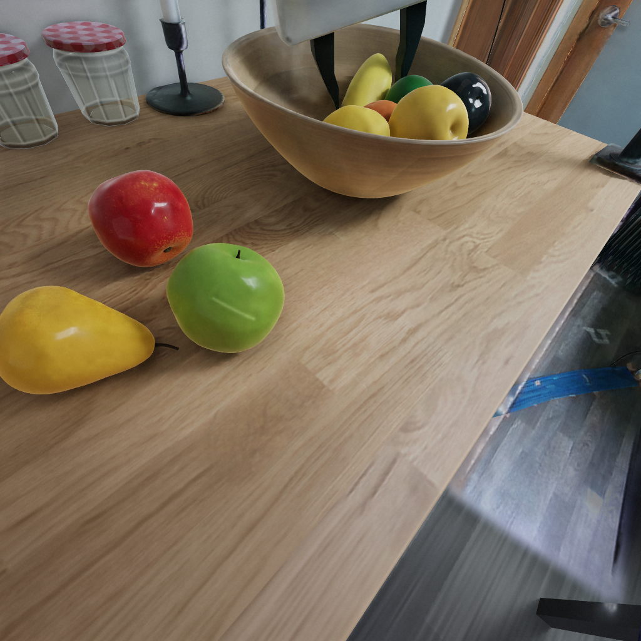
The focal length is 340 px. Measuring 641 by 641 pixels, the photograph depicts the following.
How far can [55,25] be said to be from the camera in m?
0.416

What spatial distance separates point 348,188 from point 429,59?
253 millimetres

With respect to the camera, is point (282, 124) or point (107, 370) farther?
point (282, 124)

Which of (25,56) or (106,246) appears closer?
(106,246)

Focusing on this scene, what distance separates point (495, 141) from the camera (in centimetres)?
31.6

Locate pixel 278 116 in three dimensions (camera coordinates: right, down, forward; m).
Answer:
(-0.036, -0.173, 0.289)

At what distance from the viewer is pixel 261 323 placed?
231mm

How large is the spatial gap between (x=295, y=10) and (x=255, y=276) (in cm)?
30.4

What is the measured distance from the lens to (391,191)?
363 mm

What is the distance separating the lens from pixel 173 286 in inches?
8.79

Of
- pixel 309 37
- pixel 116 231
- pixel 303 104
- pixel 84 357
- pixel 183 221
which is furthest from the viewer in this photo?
pixel 303 104

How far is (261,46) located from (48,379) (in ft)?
1.408

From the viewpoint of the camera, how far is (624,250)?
154.7cm

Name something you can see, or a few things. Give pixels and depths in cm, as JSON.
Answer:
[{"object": "red apple", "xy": [156, 232], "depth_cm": 27.3}, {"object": "glass jar", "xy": [88, 81], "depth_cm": 41.7}, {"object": "black candle holder", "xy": [174, 95], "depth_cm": 52.8}, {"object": "green apple", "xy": [201, 285], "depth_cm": 21.2}, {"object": "yellow fruit", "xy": [98, 342], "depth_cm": 21.2}]

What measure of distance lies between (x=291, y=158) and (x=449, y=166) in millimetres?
154

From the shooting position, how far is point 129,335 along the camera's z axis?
9.11 inches

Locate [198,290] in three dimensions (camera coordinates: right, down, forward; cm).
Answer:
(-7.7, -1.9, 21.3)

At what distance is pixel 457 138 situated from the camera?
1.099 feet
